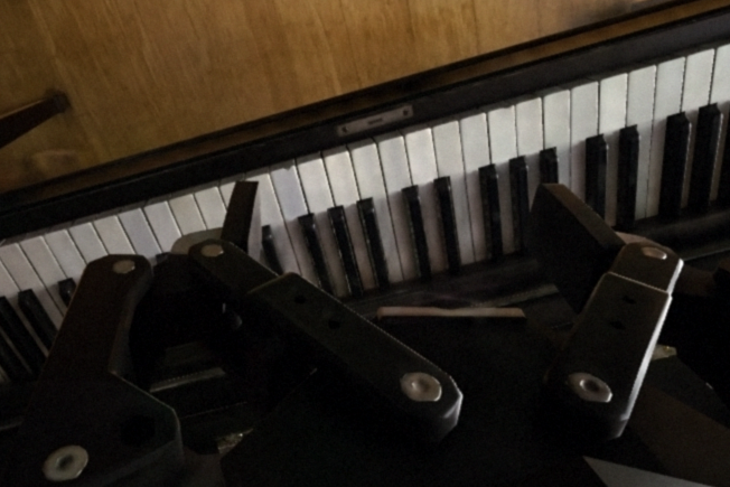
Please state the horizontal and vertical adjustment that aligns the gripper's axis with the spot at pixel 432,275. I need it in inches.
Shift it 3.9 in right and 8.2 in down.
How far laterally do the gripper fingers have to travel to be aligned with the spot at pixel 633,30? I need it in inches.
10.0 in right, roughly.
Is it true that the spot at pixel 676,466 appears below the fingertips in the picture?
Yes.
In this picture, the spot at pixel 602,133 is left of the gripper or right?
Right, no doubt.
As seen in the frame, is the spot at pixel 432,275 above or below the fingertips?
The spot at pixel 432,275 appears below the fingertips in the frame.
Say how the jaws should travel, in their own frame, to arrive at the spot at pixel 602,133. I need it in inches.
You'd move 9.2 in right, 2.8 in down and 10.6 in forward.
